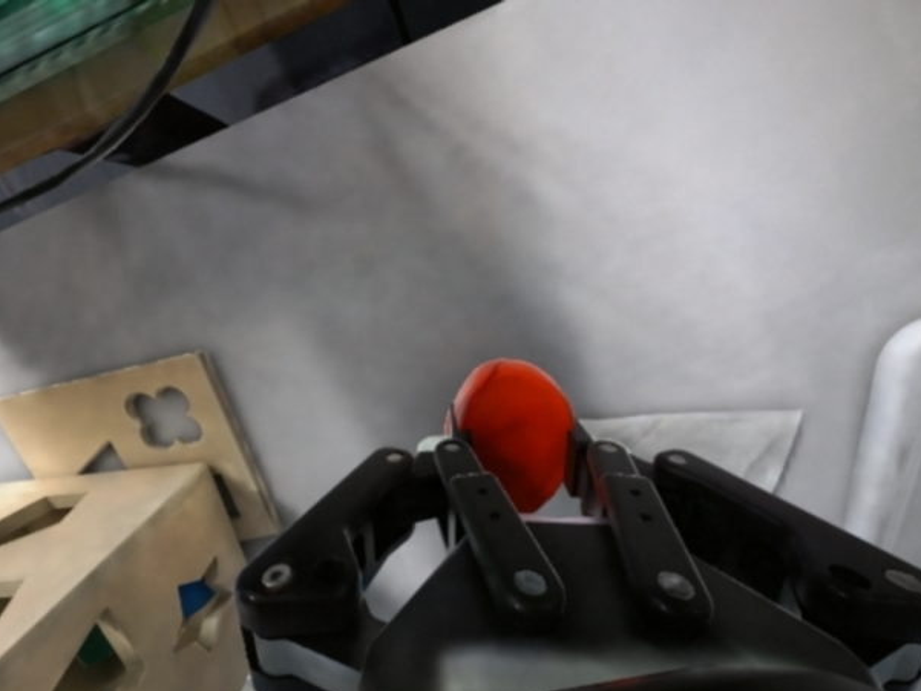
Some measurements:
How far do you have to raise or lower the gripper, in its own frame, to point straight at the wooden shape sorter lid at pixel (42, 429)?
Down: 3.0 cm

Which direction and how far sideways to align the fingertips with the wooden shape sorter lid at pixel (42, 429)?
Left: 26.7 cm

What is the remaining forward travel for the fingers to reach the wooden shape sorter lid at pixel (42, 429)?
About 5.3 cm

